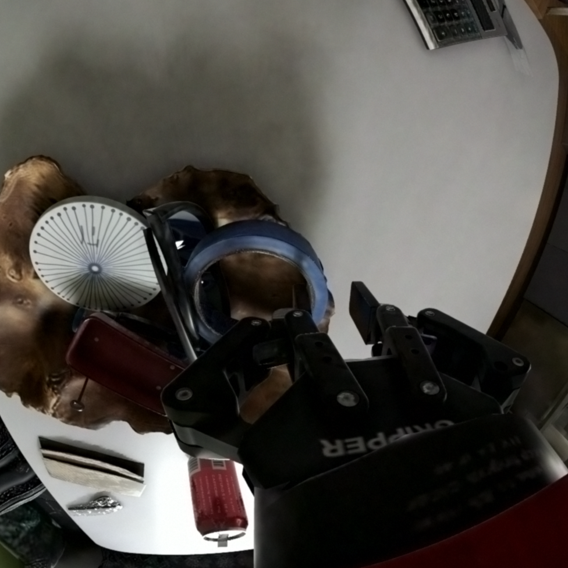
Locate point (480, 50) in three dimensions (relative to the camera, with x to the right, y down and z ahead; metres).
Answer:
(0.230, -0.272, 0.196)

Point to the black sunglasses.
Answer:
(185, 217)

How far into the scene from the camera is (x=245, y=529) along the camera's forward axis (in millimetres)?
249

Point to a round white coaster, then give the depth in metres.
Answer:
[66,255], 0.149 metres

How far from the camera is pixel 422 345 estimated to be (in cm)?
9.1

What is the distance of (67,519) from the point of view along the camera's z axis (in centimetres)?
74.4

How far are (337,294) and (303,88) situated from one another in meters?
0.191

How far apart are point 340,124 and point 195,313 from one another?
0.607ft

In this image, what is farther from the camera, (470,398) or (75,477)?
(75,477)

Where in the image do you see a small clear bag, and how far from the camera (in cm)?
(91,505), 33.5 cm

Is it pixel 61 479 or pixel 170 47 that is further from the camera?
pixel 61 479

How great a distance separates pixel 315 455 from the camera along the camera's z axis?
61 millimetres

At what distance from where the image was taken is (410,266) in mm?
293

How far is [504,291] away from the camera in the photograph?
1.275 feet

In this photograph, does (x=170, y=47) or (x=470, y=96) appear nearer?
(x=170, y=47)

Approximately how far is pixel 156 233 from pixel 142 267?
0.161ft

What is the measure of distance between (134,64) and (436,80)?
0.890 ft

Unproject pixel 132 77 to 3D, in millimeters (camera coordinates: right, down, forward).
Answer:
(-109, -147, 147)

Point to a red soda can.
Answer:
(211, 484)

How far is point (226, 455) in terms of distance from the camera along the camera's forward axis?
0.242 feet

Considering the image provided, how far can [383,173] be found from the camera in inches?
9.30
